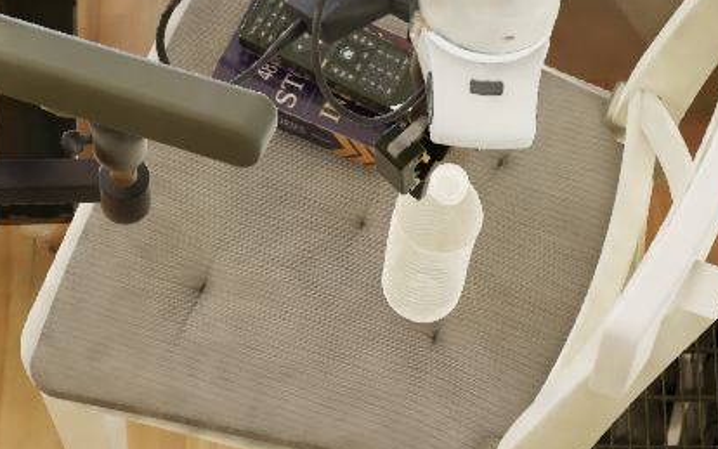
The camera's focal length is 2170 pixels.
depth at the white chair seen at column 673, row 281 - 1.24 meters
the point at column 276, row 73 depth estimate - 1.76 meters
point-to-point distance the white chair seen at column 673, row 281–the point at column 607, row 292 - 0.41 meters
